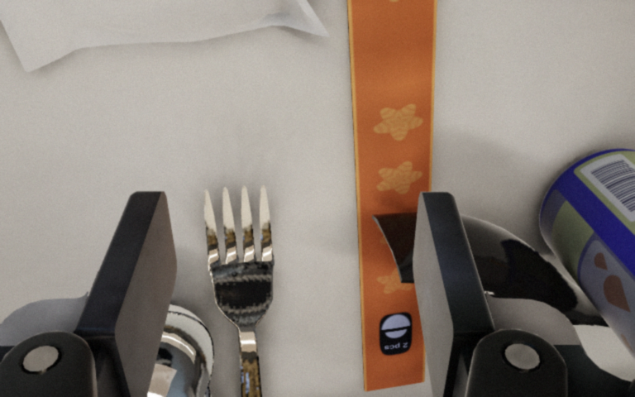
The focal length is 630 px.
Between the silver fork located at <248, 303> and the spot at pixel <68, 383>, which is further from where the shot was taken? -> silver fork located at <248, 303>
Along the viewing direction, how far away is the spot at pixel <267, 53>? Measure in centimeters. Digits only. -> 19.5
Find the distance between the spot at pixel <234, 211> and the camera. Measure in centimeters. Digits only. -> 22.4
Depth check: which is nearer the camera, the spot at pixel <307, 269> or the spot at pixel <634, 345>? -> spot at pixel <634, 345>
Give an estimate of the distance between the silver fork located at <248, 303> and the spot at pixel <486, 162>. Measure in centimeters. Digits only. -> 10.4
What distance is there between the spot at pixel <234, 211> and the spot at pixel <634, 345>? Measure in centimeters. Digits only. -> 13.6
